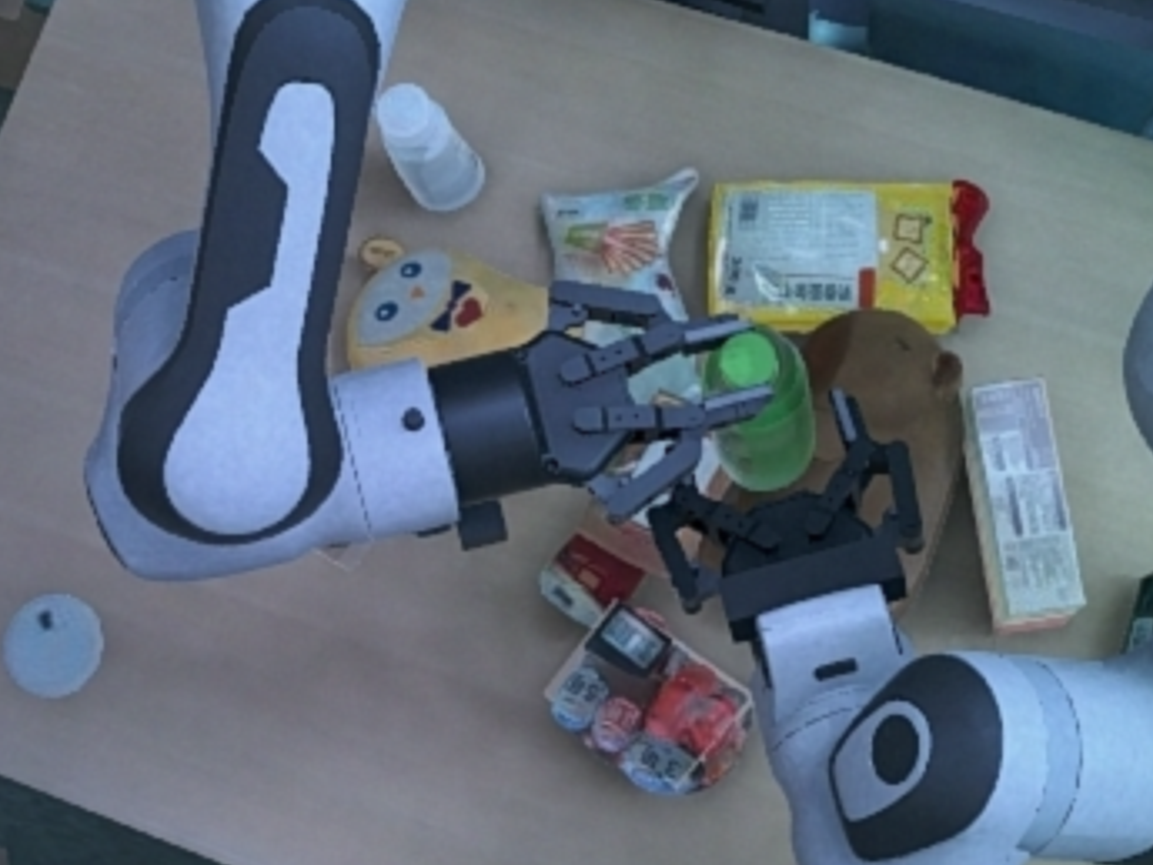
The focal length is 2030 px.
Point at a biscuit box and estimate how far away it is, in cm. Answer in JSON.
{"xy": [1031, 526], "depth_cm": 128.9}
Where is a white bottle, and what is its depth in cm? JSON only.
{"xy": [459, 168], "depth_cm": 142.9}
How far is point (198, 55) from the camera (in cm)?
152.9
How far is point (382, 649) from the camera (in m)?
1.424
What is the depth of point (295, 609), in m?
1.438
